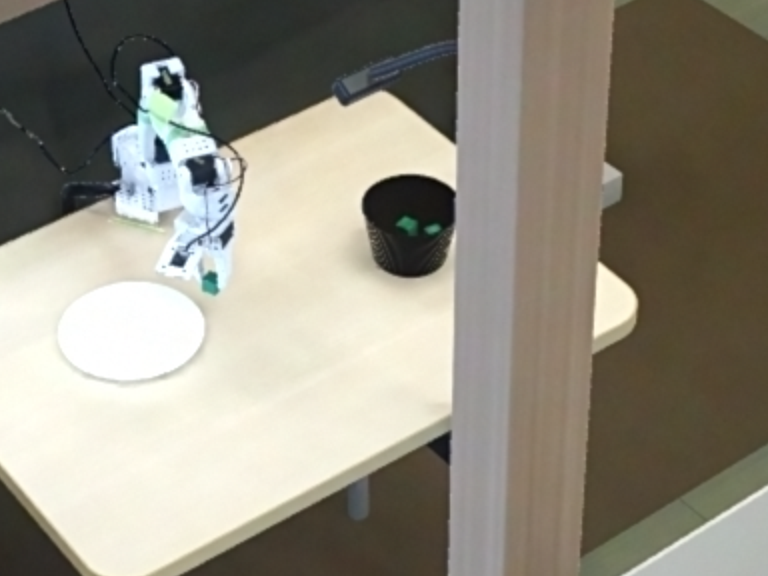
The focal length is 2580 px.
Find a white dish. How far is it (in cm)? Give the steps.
Location: (133, 313)
Opposite edges: (60, 331), (203, 331)
Span in the image = 203 - 60 = 143 px
Physical span: about 17.7 cm
Depth = focal length * physical span / span in the image = 2580 * 17.7 / 143 = 319.3 cm
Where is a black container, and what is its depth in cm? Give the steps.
Location: (381, 223)
Opposite edges: (408, 174), (408, 278)
Span in the image = 278 - 174 = 104 px
Physical span: about 13.9 cm
Depth = focal length * physical span / span in the image = 2580 * 13.9 / 104 = 344.8 cm
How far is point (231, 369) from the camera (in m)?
3.131
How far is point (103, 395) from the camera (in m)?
3.098
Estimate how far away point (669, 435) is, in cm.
408.0
